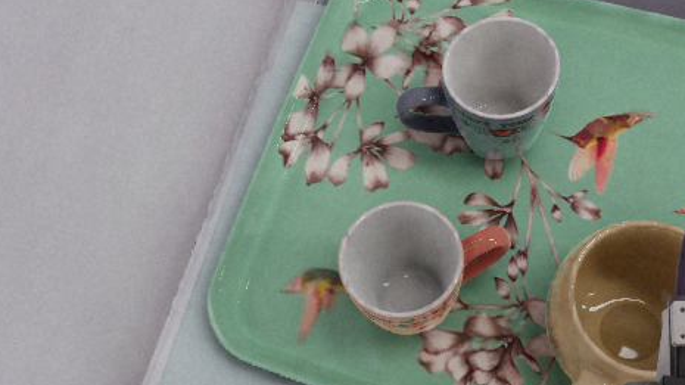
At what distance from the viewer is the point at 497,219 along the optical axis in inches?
24.79

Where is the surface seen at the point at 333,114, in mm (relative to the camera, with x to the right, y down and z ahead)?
(-6, -55, 676)

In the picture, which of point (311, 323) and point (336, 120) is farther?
point (336, 120)

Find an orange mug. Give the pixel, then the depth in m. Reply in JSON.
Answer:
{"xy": [399, 266], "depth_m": 0.614}

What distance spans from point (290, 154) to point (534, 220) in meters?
0.172

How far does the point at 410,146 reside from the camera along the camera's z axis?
0.658 metres

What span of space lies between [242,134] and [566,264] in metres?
0.274

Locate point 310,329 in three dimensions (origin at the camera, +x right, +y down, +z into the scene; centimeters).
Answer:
(-2.1, 8.9, 62.0)

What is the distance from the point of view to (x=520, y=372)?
0.590m

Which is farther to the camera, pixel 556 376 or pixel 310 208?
pixel 310 208

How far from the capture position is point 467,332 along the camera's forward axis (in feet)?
1.982

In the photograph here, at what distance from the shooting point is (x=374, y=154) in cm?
66.0

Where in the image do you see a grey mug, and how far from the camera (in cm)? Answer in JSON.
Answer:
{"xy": [501, 118], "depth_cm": 55.8}

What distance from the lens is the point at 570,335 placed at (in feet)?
1.685

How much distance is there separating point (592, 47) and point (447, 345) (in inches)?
9.14

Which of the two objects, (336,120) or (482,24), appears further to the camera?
(336,120)

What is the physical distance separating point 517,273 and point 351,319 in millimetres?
111

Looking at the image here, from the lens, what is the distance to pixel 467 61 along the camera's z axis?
61.1 cm

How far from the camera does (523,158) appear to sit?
64.3cm
